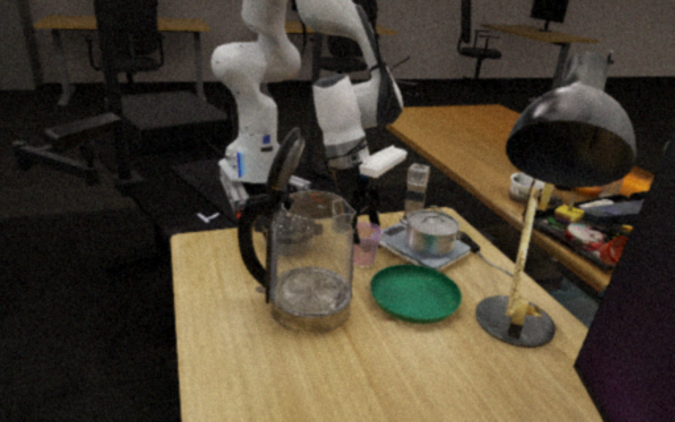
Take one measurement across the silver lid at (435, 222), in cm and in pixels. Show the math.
True size ≈ 12.3 cm
Edge pixels: (406, 218), (459, 227)
Apparent size = √((459 − 406)² + (227 − 218)²) = 54 px
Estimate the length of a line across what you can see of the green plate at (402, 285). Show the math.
True size ≈ 18.4 cm
Edge pixels: (370, 294), (461, 294)
Apparent size = 461 − 370 = 91 px
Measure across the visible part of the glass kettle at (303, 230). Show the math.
True size ≈ 21.6 cm
Edge pixels: (237, 228), (353, 233)
Apparent size = √((353 − 237)² + (233 − 228)²) = 116 px
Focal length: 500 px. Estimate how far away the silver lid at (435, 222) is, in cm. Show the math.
Depth = focal length × true size / apparent size = 500 × 12.3 / 54 = 113.9 cm
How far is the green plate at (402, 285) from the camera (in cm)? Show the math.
Depth = focal length × true size / apparent size = 500 × 18.4 / 91 = 101.1 cm
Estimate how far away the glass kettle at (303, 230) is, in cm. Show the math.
Depth = focal length × true size / apparent size = 500 × 21.6 / 116 = 93.1 cm
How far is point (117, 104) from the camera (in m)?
1.457
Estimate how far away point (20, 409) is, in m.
1.656
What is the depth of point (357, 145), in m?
1.000
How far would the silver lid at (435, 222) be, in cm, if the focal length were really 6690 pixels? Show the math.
Depth = focal length × true size / apparent size = 6690 × 12.3 / 54 = 1523.8 cm
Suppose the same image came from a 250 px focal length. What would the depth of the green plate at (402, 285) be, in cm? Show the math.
Depth = focal length × true size / apparent size = 250 × 18.4 / 91 = 50.5 cm
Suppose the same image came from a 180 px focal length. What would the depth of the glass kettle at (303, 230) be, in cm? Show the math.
Depth = focal length × true size / apparent size = 180 × 21.6 / 116 = 33.5 cm
